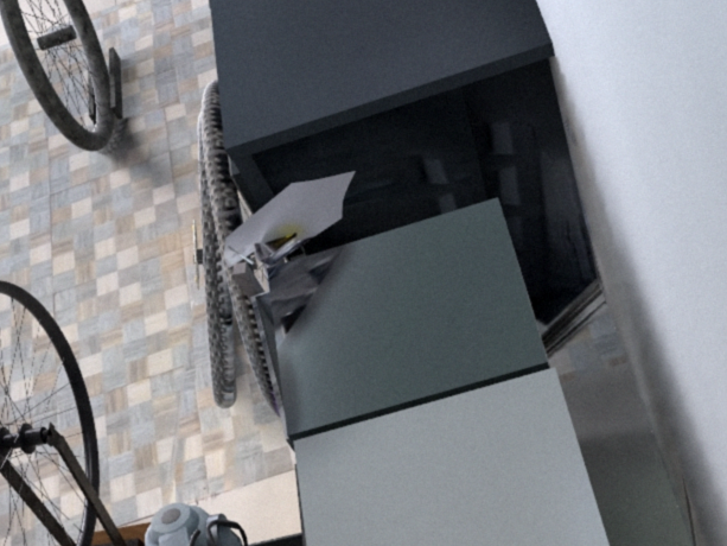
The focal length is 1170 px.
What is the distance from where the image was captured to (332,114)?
1.964 meters

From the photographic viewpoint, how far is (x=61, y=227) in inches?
127.06

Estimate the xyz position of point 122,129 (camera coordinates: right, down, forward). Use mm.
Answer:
(-701, -416, 3395)

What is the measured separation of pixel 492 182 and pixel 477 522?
97.3cm

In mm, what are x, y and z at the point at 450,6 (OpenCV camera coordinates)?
(150, -462, 2037)

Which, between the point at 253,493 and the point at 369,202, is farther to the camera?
the point at 253,493

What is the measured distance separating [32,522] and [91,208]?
0.942m

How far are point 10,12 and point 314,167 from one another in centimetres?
120.2

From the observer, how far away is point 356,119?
1.980 metres

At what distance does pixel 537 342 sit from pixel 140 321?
153.3cm

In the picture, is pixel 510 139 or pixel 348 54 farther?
pixel 510 139

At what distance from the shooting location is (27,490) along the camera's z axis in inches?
92.06

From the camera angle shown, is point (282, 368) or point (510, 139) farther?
point (510, 139)

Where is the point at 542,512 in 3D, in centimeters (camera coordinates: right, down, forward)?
(22.6, 30.2, 148.7)

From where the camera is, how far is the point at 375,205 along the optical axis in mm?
2199

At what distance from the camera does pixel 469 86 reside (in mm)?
2124

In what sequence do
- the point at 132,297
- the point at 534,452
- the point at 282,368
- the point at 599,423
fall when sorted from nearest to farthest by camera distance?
the point at 534,452
the point at 282,368
the point at 599,423
the point at 132,297

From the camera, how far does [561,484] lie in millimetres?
1502

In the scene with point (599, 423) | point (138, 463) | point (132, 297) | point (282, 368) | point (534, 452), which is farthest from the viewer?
point (132, 297)

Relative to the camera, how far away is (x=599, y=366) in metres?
2.496

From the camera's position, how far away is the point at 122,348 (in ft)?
9.528

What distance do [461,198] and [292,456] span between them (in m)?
0.736

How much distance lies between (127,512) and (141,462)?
0.406ft
